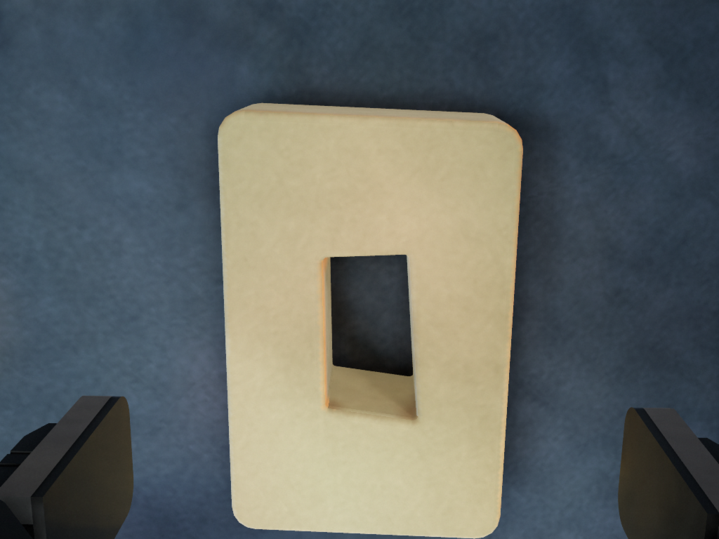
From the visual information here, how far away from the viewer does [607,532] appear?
24.2 cm

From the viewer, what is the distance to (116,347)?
0.23m

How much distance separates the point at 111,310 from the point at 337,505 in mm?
80

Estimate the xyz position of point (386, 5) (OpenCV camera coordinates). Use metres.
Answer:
(0.007, -0.065, 0.208)

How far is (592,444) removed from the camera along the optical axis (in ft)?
0.77

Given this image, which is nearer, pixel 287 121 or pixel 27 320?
pixel 287 121

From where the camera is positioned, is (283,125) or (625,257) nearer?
(283,125)

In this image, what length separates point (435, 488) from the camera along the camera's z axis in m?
0.21

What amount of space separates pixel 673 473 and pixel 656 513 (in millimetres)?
10

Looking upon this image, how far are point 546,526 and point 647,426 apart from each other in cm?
12.0

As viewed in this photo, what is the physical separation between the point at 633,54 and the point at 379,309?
9.1 cm

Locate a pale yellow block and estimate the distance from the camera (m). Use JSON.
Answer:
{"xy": [285, 185], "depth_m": 0.189}

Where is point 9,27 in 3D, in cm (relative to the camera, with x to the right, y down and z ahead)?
(-8.7, -6.0, 21.2)

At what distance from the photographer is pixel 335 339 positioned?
0.23 meters

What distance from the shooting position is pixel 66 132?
0.22 meters

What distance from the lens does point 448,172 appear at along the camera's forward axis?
188mm

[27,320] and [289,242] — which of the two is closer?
[289,242]

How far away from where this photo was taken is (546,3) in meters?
0.21
